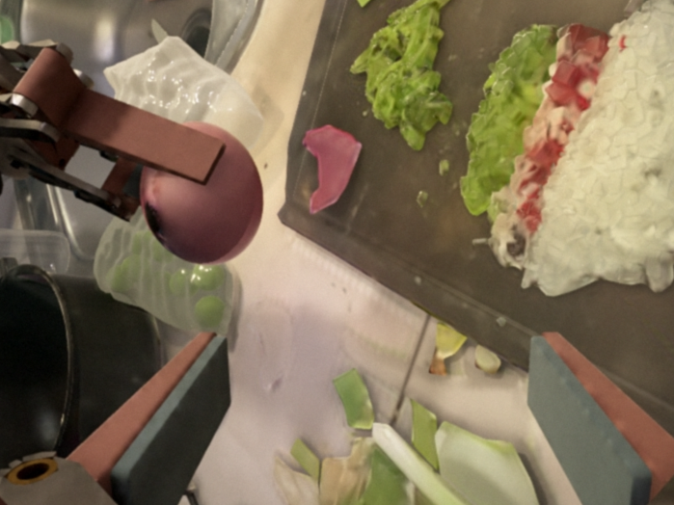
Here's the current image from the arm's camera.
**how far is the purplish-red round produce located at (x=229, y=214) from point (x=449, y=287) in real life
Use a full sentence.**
Measured point to point, point (x=449, y=287) and the purplish-red round produce located at (x=229, y=214) are 121 mm apart.

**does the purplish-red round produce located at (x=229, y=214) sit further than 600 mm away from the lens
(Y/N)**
N

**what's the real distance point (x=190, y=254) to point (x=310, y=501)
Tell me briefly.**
As the crow flies, point (x=190, y=254) to point (x=310, y=501) is 215 mm.

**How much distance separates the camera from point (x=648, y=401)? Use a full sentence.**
By my estimate, point (x=648, y=401) is 216 mm from the camera.

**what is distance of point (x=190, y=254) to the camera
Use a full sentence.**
From the viewpoint of this photo, point (x=190, y=254) is 245 mm away.

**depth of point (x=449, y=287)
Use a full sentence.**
From the viewpoint of this photo, point (x=449, y=287) is 290 mm away.

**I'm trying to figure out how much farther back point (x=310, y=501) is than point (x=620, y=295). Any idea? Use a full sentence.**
Along the optical axis, point (x=310, y=501) lies beyond point (x=620, y=295) by 149 mm.

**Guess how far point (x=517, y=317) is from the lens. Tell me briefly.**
The range from the camera to point (x=517, y=317) is 261 mm.

